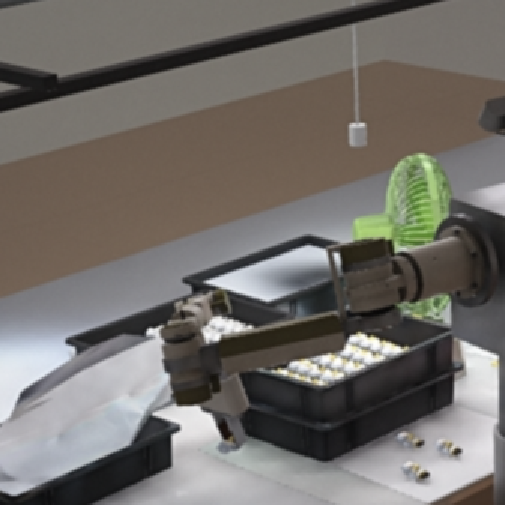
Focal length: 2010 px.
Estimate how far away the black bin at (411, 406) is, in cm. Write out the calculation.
True size: about 46.3 cm
Edge pixels: (251, 438), (453, 399)
Apparent size = sqrt((453 - 251)^2 + (438 - 399)^2) = 206 px
Distance = focal length * true size / apparent size = 2010 * 46.3 / 206 = 451.8 cm
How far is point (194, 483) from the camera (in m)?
4.08
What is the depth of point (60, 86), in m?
3.33
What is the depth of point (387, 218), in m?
4.74
